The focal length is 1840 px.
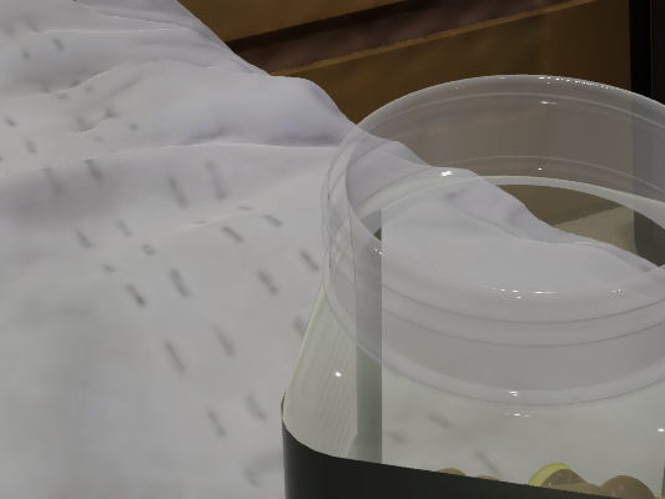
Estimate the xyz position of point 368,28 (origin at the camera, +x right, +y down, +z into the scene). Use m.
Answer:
(0.039, -0.237, 1.967)

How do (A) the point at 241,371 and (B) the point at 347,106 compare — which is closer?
(A) the point at 241,371

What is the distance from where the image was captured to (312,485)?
11.21 inches

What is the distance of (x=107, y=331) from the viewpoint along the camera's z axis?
0.453 meters

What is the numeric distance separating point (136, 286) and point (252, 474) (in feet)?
0.241

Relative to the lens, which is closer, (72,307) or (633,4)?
(72,307)

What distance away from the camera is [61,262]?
0.496 metres

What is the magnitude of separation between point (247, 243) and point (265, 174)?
0.188 ft

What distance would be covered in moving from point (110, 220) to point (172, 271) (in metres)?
0.049

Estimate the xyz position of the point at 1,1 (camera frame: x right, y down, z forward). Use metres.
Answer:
(-0.123, -0.092, 0.687)

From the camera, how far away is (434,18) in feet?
6.552

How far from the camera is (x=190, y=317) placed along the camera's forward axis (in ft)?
1.499

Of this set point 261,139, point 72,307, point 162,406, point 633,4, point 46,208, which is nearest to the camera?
point 162,406

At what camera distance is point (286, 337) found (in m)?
0.446

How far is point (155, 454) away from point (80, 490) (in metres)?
0.021

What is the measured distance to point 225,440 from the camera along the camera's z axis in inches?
16.76

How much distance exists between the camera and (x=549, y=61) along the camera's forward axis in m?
2.044

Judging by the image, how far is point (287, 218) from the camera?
0.484m

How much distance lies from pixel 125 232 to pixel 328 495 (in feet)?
0.766

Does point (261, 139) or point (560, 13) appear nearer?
point (261, 139)

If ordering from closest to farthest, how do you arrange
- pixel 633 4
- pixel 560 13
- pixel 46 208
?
pixel 46 208
pixel 633 4
pixel 560 13

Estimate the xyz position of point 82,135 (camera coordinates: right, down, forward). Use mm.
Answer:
(-79, -36, 582)

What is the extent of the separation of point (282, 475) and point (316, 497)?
123 mm
